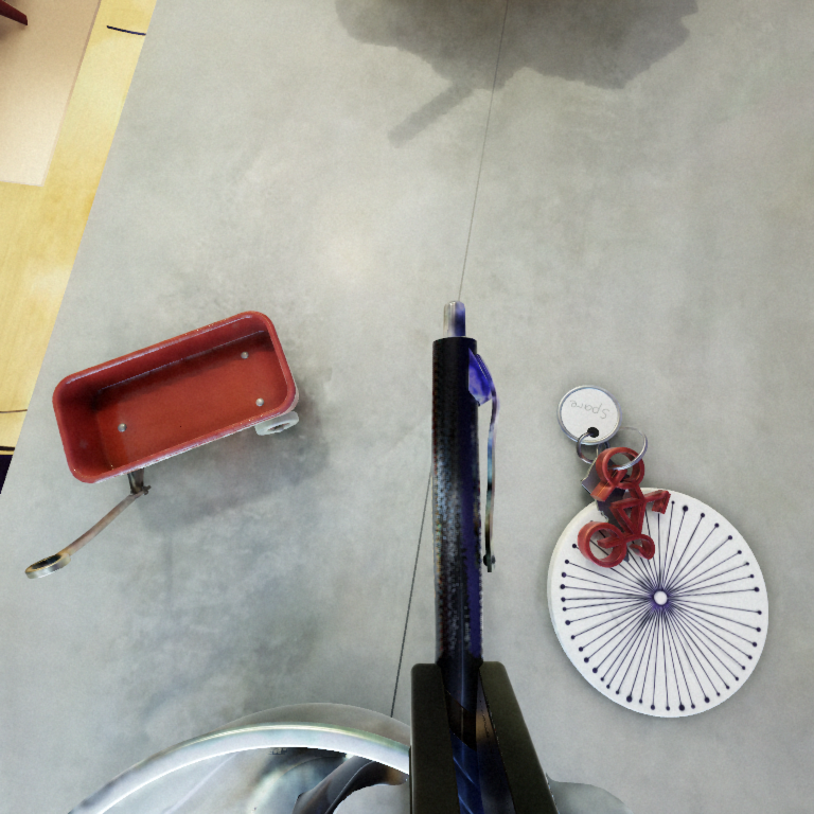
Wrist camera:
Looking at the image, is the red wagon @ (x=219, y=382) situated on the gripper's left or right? Left!
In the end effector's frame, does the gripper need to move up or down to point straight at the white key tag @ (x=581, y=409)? It's up in the gripper's frame.
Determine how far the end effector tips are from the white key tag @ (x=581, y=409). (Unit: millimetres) 155 millimetres away.
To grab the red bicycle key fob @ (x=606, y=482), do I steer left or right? Right!
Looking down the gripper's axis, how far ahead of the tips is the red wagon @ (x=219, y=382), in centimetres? The red wagon @ (x=219, y=382) is 9.6 centimetres ahead.
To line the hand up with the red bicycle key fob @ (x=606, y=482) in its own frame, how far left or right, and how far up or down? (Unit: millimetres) You'd move 84 millimetres right and 34 millimetres up.
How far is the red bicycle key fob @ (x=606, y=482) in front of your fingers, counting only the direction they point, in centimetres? 9.6 centimetres in the pointing direction.
